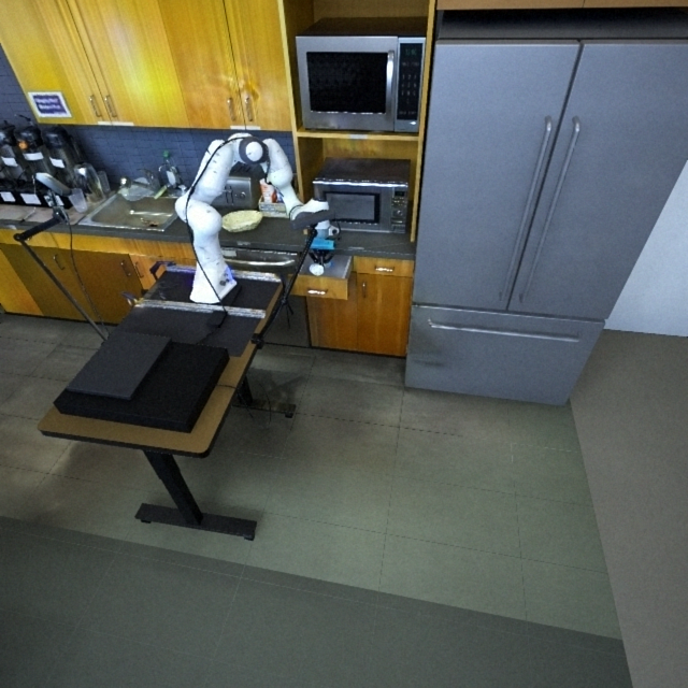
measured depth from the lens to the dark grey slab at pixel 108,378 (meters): 1.52
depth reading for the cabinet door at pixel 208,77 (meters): 2.11
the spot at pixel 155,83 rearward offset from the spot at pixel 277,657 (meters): 0.45
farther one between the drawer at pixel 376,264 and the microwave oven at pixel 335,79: drawer
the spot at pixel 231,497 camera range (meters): 2.22
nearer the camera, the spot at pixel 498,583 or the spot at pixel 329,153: spot at pixel 498,583
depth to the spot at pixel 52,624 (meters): 1.84
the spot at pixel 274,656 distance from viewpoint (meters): 1.73
